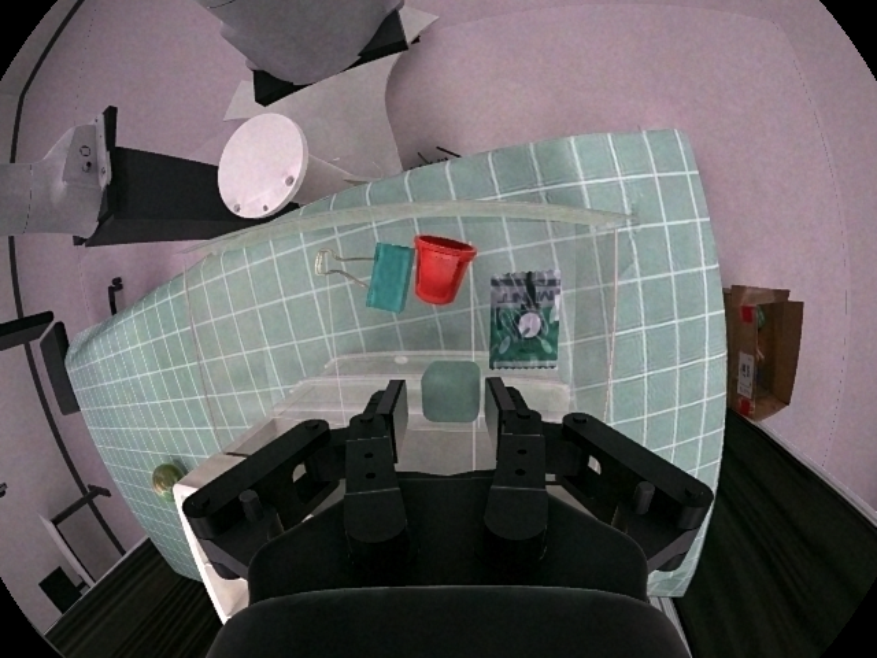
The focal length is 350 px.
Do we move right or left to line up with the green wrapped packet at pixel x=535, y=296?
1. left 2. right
2. right
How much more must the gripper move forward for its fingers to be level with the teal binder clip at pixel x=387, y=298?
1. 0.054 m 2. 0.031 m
2. 0.031 m
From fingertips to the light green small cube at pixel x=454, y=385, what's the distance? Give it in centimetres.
1.0 cm
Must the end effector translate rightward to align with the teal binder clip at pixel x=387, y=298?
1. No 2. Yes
1. No
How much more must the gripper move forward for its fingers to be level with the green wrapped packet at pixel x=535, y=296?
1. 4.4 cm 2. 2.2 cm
2. 2.2 cm
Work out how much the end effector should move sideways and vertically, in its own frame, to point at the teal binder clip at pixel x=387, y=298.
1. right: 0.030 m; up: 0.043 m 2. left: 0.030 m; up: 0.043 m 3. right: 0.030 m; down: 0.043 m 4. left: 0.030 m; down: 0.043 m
2. left: 0.030 m; up: 0.043 m
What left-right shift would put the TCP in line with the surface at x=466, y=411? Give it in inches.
Right: 0.4 in
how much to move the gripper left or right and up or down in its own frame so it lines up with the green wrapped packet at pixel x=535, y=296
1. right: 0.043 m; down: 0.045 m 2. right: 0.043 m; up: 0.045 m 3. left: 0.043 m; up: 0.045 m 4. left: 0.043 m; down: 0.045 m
2. right: 0.043 m; up: 0.045 m
